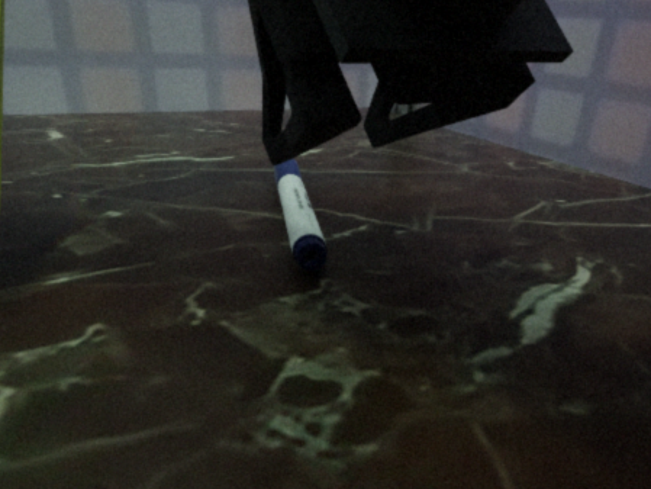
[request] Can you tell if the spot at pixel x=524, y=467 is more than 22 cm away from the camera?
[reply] No
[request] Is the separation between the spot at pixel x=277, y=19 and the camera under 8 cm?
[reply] No
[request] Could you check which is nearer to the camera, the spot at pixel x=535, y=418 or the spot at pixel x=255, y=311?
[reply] spot at pixel x=535, y=418
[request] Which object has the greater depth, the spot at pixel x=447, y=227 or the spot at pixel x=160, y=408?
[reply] spot at pixel x=447, y=227
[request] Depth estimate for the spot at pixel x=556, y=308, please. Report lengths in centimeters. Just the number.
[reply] 20.7
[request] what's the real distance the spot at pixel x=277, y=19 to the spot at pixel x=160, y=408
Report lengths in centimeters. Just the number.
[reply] 12.8
